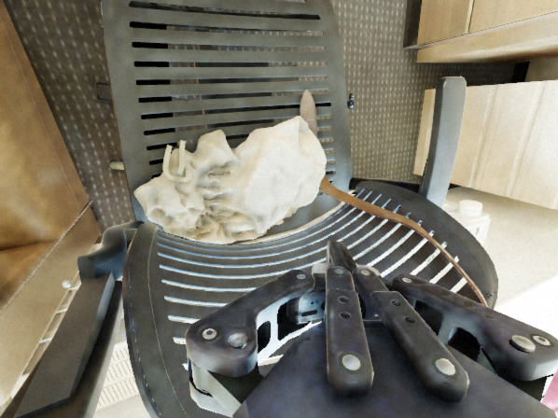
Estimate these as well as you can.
| fingertip plane to the brown strap at 360,205 (cm) | 31.6 |
| the crumpled cream cloth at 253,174 separation from fingertips (cm) | 34.0 |
| lateral move to align with the surface at 277,251 (cm; positive means right) | -5.3 |
